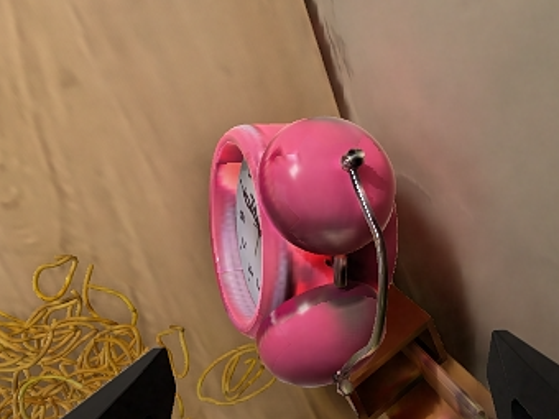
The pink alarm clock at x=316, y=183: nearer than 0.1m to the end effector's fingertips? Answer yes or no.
Yes
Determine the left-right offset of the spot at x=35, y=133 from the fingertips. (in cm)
About 13.3cm left, I think.
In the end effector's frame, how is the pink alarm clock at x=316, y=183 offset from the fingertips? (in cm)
Go 0.3cm left, 2.3cm up and 4.8cm forward.
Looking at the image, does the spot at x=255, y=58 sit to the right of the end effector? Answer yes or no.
No
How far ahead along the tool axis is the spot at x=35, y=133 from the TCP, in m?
It's 0.128m.
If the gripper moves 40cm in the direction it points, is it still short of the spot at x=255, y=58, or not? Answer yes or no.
No
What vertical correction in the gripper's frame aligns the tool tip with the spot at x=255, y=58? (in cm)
It's 3.9cm up in the gripper's frame.
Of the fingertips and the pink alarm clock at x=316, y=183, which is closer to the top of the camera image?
The pink alarm clock at x=316, y=183 is nearer the top of the camera image than the fingertips.
